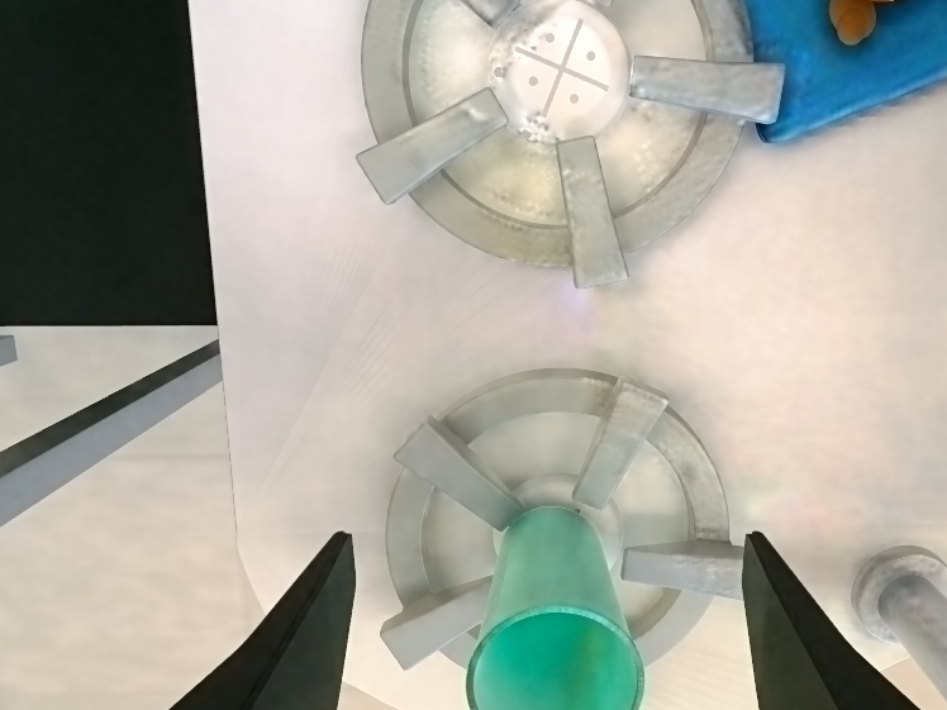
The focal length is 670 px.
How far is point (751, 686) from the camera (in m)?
0.279
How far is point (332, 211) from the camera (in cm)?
23.7
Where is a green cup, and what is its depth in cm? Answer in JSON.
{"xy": [553, 619], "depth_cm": 23.5}
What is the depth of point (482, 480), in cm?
23.3
